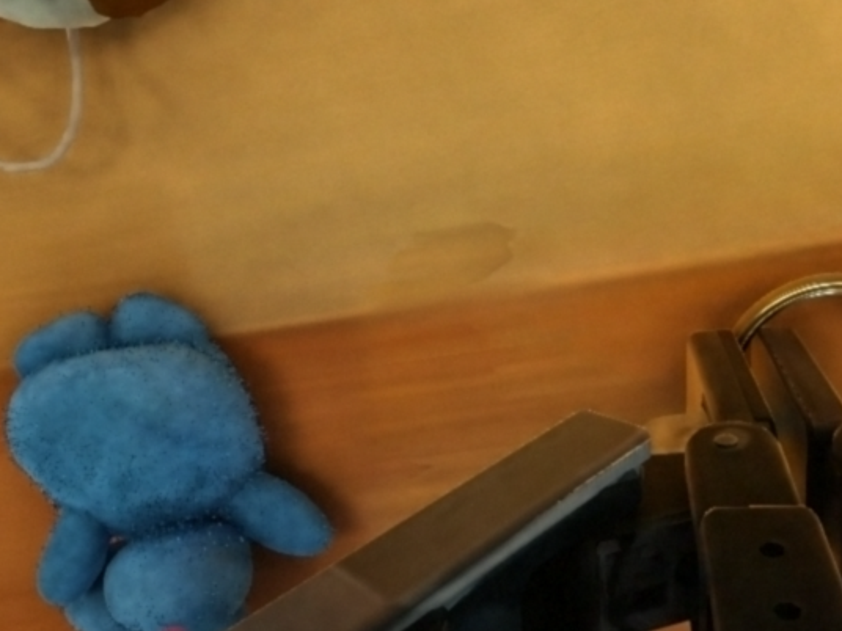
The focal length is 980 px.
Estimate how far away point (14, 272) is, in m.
0.174
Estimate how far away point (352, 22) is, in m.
0.160
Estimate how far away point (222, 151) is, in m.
0.167
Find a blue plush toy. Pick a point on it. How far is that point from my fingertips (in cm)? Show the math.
Where the fingertips would meet: at (740, 376), depth ≈ 16.8 cm
Blue plush toy: at (150, 457), depth ≈ 16.0 cm
Forward = object depth - fingertip depth = 16.0 - 16.8 = -0.8 cm
Right of the fingertips ≈ -9.8 cm
Down from the fingertips ≈ 1.2 cm
Straight-line distance = √(forward² + right² + down²) = √((-0.8)² + (-9.8)² + 1.2²) = 9.9 cm
